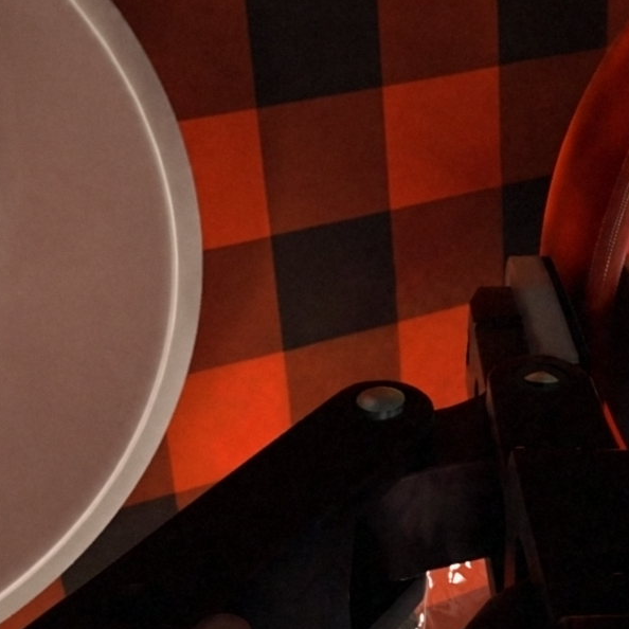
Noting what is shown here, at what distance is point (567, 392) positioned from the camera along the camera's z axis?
0.119 m

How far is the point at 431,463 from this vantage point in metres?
0.116

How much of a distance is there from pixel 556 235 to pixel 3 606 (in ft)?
0.528

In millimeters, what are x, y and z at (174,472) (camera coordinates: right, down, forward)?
(-45, 51, 342)

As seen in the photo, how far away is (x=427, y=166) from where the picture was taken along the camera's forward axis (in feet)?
1.081

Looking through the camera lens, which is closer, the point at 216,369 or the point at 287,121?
the point at 287,121

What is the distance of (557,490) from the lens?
9.5 centimetres

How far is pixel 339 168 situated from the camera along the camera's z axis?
320 millimetres

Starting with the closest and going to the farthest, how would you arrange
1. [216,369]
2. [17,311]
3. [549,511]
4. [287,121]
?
[549,511], [17,311], [287,121], [216,369]

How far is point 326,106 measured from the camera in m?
0.310

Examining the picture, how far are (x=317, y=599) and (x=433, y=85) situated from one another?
0.783 ft

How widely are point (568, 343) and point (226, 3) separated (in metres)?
0.188

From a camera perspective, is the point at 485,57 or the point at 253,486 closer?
the point at 253,486

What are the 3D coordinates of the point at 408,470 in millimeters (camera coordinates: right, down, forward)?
(10, 17, 114)

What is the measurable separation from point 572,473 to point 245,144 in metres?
0.224

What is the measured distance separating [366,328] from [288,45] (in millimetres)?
99

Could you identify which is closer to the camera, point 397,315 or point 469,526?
point 469,526

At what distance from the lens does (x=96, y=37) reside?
0.206 m

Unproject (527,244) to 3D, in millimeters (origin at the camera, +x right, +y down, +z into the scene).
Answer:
(74, -24, 355)

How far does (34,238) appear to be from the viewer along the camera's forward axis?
0.277m

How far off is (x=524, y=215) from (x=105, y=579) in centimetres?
27.7

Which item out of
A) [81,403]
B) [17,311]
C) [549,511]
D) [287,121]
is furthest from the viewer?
[287,121]

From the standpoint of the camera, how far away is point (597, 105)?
0.162 metres
